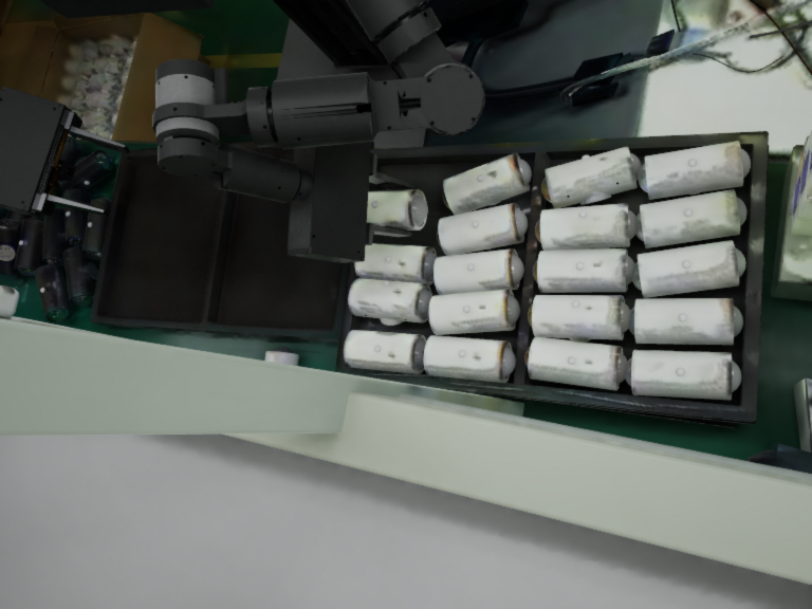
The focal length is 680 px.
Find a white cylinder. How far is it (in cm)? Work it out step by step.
Position in the image: (658, 327)
Edge pixels: (685, 298), (685, 344)
Size in pixels = 344 - 298 = 46 px
True size ~ 5.2 cm
Depth = focal length * true size / size in pixels = 680 * 5.2 / 46 = 76.9 cm
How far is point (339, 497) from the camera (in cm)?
55.2
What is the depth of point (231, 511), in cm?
59.0
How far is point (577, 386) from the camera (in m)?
0.84
